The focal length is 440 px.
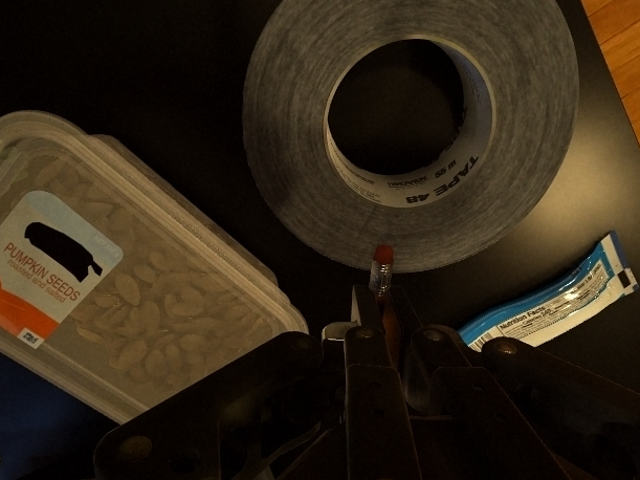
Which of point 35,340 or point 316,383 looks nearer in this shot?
point 316,383

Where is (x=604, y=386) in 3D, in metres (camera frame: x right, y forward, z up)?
(0.067, 0.102, -0.034)

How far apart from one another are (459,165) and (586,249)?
125 mm

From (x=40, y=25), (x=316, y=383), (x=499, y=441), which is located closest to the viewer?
(x=499, y=441)

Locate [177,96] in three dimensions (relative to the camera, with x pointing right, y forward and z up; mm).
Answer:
(-80, 248, 80)

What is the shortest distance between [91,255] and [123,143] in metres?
0.08

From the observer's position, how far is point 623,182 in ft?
0.87

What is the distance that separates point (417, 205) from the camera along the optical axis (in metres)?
0.22

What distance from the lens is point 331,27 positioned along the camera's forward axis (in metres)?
0.19

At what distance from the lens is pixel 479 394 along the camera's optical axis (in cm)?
9.0

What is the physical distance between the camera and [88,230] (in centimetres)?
21.2

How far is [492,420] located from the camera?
0.08 m

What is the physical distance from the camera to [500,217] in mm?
224

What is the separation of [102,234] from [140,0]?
12.1cm

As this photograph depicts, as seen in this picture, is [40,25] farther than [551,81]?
Yes

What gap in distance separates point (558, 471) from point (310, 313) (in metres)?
0.25

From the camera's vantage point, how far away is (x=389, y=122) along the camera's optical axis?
0.25 m
